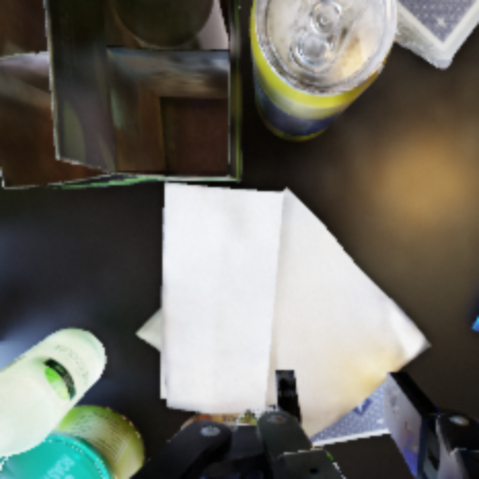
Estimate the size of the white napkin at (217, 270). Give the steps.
Real size ~ 17.3 cm
Opposite edges: (205, 412), (224, 189)
Size in the image = sqrt((224 - 205)**2 + (412 - 189)**2) = 224 px
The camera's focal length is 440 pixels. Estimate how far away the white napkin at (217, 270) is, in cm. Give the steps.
Depth = focal length * real size / size in the image = 440 * 17.3 / 224 = 34.0 cm
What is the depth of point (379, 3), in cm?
16.6
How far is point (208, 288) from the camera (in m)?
0.323
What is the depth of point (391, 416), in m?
0.161
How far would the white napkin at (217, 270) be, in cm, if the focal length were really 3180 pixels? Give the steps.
Depth = focal length * real size / size in the image = 3180 * 17.3 / 224 = 245.6 cm
